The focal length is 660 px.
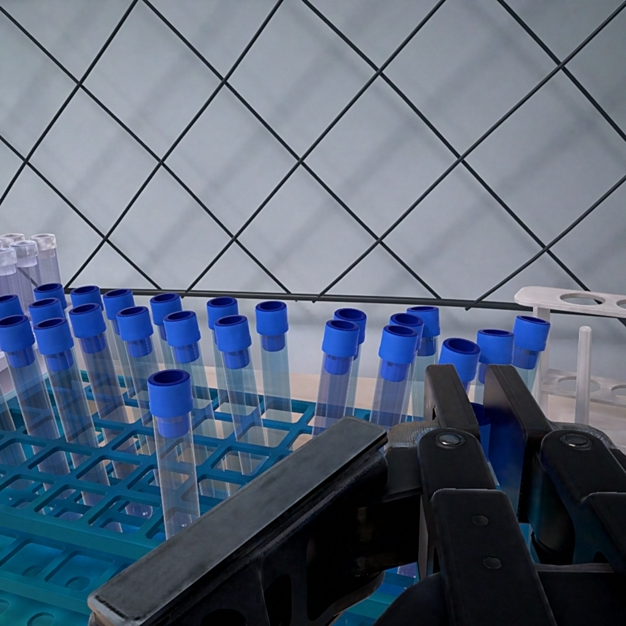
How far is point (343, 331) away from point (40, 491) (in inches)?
7.68

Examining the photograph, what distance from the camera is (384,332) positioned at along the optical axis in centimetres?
24.3

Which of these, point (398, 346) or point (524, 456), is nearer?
point (524, 456)

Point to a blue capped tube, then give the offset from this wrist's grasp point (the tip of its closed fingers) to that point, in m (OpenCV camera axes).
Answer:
(266, 323), offset (-0.058, -0.018, 0.100)

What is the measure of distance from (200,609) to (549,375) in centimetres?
30.0

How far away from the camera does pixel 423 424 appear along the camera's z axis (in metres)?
0.14

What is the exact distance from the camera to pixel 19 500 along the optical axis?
0.29 metres

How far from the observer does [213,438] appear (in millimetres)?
274

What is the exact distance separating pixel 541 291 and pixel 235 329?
0.17 metres

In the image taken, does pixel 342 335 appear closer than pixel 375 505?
No

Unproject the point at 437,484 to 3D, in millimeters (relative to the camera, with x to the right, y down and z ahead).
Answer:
(21, 29, 110)

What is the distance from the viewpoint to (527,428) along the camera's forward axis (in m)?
0.13

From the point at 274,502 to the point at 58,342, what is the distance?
0.18 m

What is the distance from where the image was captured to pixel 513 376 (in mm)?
157

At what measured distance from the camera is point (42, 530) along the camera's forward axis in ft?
0.73

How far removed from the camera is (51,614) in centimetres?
26.2

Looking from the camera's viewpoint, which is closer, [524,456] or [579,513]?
[579,513]

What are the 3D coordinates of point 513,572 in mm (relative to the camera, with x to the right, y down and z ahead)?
(26, 33, 84)
